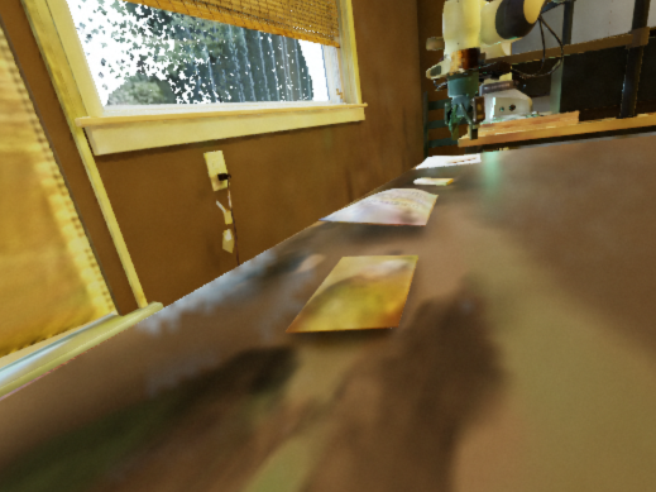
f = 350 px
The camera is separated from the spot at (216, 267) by 113.1cm.
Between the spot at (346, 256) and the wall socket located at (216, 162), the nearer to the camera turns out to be the spot at (346, 256).
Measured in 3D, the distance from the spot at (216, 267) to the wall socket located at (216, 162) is 33.6cm.
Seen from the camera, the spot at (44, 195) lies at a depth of 74.6cm.
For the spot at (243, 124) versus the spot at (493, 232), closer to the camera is the spot at (493, 232).
